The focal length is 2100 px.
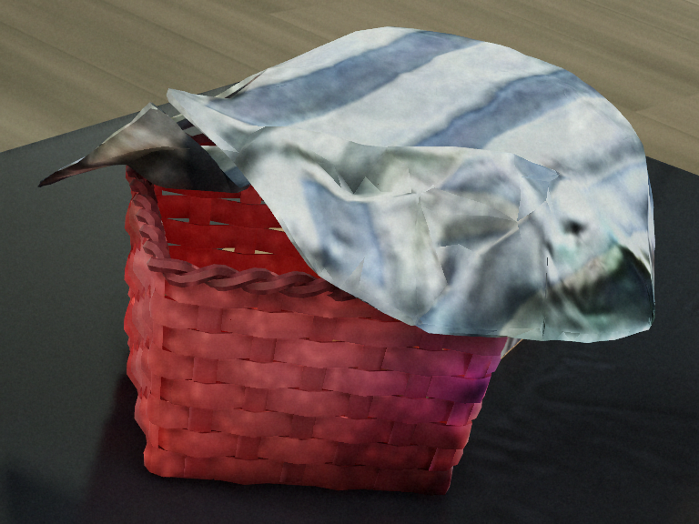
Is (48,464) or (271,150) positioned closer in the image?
(271,150)

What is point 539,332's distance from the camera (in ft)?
2.288

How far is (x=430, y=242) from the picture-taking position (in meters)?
0.698

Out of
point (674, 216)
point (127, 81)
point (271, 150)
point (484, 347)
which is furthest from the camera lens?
point (127, 81)

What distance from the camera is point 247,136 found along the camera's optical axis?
0.703m

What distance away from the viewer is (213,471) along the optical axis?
0.754m

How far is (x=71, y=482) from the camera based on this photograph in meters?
0.739

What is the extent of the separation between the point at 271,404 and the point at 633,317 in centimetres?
13.1

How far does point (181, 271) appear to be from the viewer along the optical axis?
0.709 metres

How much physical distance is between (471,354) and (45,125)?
4.883ft

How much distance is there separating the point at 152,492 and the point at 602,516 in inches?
6.71

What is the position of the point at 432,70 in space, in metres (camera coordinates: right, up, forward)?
(0.031, 0.071, 0.780)

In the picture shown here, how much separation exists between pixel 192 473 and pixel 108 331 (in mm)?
118

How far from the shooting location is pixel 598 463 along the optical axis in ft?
2.703

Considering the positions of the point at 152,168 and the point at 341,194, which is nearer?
the point at 341,194

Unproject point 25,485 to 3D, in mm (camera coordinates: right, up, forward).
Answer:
(-113, -78, 731)

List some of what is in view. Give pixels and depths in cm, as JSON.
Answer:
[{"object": "striped tea towel", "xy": [433, 143], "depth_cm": 74.3}]

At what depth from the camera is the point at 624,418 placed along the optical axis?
865mm
